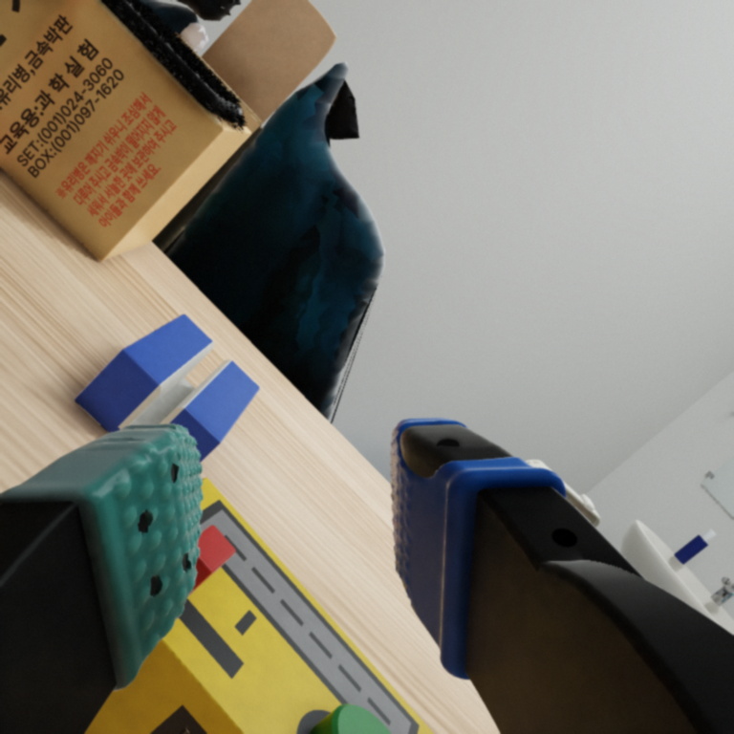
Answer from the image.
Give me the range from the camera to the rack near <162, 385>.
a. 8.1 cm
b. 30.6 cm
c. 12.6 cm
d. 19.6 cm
b
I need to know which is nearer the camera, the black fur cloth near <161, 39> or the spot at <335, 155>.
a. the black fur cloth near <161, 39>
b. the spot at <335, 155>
a
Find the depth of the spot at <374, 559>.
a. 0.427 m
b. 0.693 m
a
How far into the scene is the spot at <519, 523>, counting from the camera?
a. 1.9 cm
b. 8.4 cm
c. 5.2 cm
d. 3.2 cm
b
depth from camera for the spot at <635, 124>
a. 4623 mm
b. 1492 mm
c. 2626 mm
b
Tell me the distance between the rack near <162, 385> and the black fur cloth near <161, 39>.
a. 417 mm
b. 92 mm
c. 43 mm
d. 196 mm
d
